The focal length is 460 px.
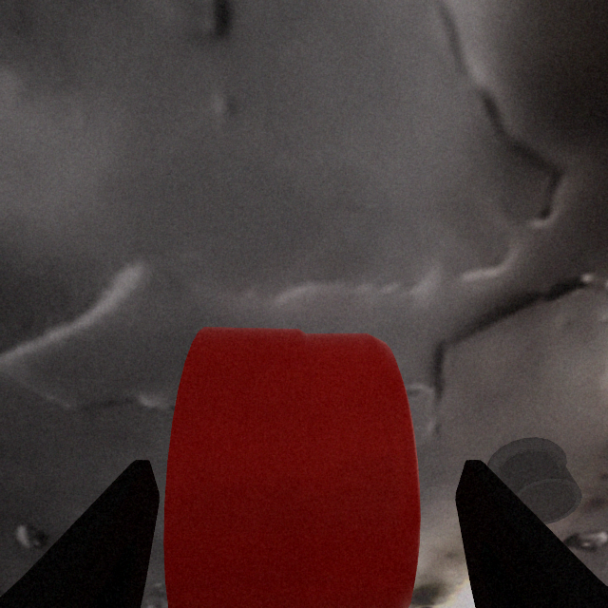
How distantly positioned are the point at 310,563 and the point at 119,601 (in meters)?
0.040

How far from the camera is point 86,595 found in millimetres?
70

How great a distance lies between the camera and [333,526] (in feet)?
0.231

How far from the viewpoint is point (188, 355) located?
0.083 meters

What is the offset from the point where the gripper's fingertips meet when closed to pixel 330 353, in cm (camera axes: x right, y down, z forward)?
(0.4, -2.8, -1.4)

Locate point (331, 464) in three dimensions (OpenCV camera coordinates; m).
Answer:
(0.004, 0.025, 0.072)

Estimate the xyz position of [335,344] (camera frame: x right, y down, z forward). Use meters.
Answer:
(0.006, 0.008, 0.090)

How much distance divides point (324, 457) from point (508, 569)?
1.49 inches

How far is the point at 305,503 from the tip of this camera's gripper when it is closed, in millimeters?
31

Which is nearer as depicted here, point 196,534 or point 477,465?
point 196,534

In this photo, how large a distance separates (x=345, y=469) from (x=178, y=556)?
28 millimetres

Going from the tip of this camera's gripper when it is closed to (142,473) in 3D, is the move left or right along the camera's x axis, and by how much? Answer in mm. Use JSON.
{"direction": "left", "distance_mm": 33}

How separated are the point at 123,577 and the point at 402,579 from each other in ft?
0.172

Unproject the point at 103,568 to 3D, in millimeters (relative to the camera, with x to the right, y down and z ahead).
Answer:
(-33, 44, 75)

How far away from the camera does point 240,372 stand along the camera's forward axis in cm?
8.0

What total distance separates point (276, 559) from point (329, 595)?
0.011m

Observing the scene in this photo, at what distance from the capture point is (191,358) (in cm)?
8.2

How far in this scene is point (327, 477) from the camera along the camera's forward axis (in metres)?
0.071

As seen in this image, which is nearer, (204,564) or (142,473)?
(204,564)

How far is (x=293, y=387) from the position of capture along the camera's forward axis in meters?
0.078

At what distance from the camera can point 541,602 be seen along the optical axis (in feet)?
0.222

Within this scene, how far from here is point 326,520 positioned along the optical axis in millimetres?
70

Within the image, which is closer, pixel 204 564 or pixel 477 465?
pixel 204 564
